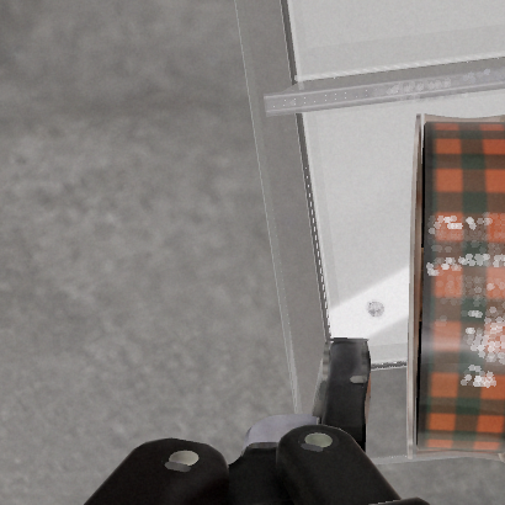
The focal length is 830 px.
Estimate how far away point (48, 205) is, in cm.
29.4
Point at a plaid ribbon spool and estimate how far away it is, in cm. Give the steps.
Location: (458, 161)
Edges: (466, 456), (474, 118)
Apparent span = sqrt((474 - 466)**2 + (456 - 118)**2) = 338 px
Real span ~ 8.7 cm
Distance from the camera = focal length * real span / apparent span = 830 * 8.7 / 338 = 21.4 cm
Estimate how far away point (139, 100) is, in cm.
27.7
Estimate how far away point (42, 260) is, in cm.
30.1
